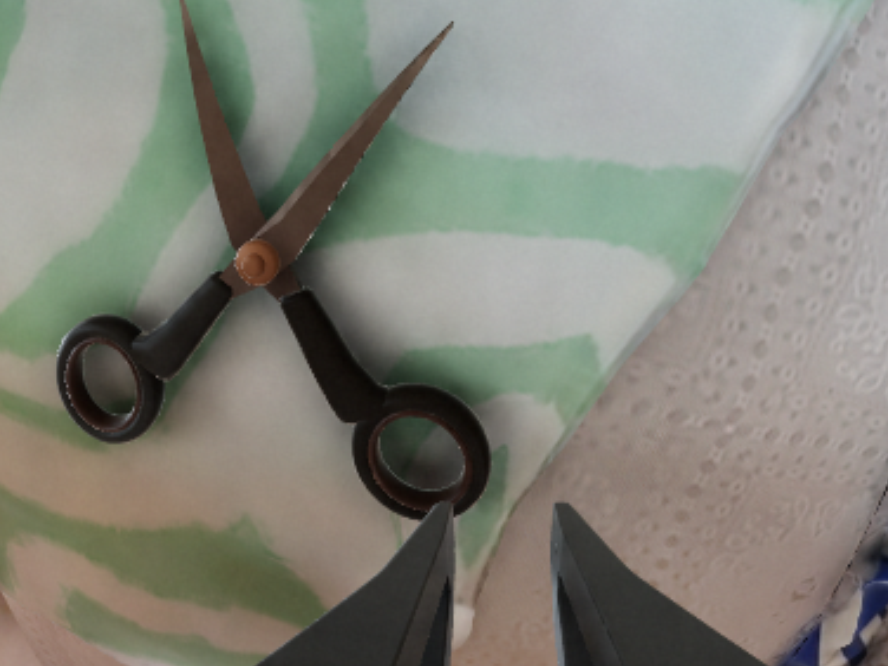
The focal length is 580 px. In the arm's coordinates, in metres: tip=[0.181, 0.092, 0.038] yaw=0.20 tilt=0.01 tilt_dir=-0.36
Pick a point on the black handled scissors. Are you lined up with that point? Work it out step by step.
Black handled scissors: pixel (315, 329)
Spot straight below the gripper: (500, 441)
Offset right in the image ≈ -0.039 m
Offset up in the image ≈ 0.035 m
Image right, in the arm's axes = (cos(yaw), sin(yaw)) = (cos(0.20), sin(0.20)) = (0.980, 0.199)
Image up, in the arm's axes = (-sin(yaw), cos(yaw)) = (-0.199, 0.980)
Move = offset right × image right + offset up × image up = -0.039 × (0.980, 0.199) + 0.035 × (-0.199, 0.980) = (-0.045, 0.027) m
Goal = tip + move = (0.181, 0.092) + (-0.045, 0.027) = (0.136, 0.119) m
Distance to move = √((-0.045)² + 0.027²) = 0.052 m
Lined up (within 0.02 m)? 0.052 ≥ 0.02, so no
